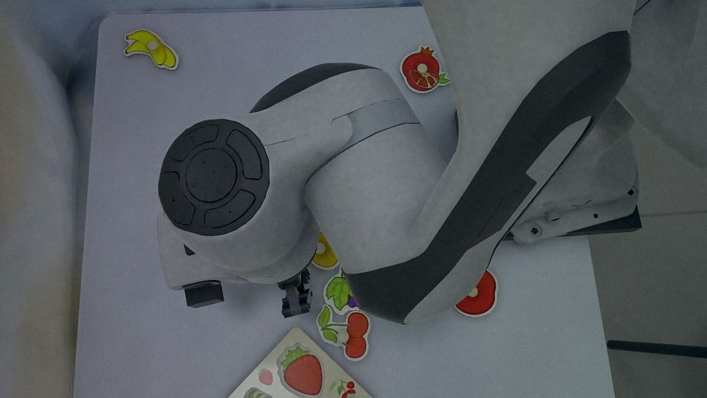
Question: What's the camera depth reading for point column 691, row 233?
a. 304.9 centimetres b. 1129.5 centimetres c. 158.4 centimetres d. 586.8 centimetres
Answer: c.

Question: How far is point column 467, row 179 from me, looking through this camera?
a. 17.6 centimetres b. 52.6 centimetres c. 10.2 centimetres d. 30.4 centimetres
Answer: d.

Question: Estimate the distance between the camera and point column 701, row 354.
a. 75.9 centimetres b. 30.8 centimetres c. 119.0 centimetres d. 48.3 centimetres
Answer: c.

Question: Which of point column 687, row 65 and point column 478, row 331 is at the front, depth-wise?
a. point column 687, row 65 b. point column 478, row 331
Answer: a.

Question: Work out how far point column 327, row 252 is from the camera's viewpoint.
a. 75.1 centimetres b. 248.3 centimetres c. 136.5 centimetres
Answer: a.

Question: how far away is point column 121, row 221 from the camera in this shot
a. 51.9 centimetres b. 75.0 centimetres
Answer: b.

